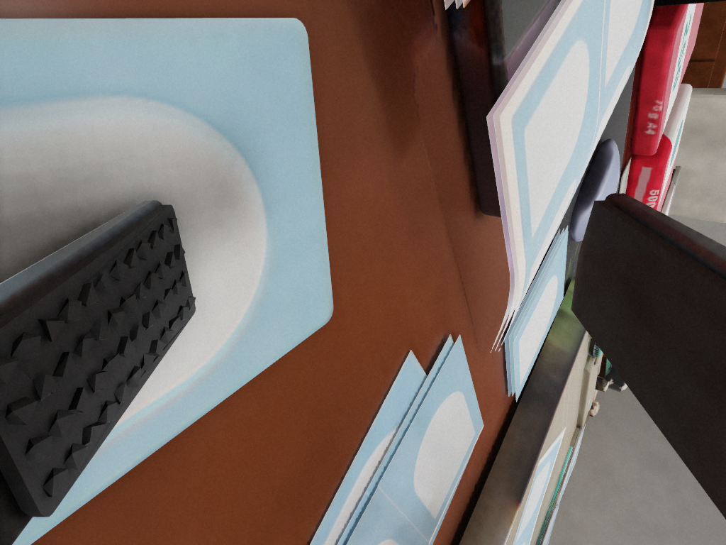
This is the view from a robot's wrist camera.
**What is the distance between the camera and pixel (237, 389), in meters?**
0.133

**Estimate the distance between the camera and the blue double arch card at (442, 452). Use meters.**
0.298

**does the red paper pack at (674, 54) sit further than 0.4m away from the lens
Yes or no?**
Yes

**depth of pixel (218, 434)
Use meters.**
0.135

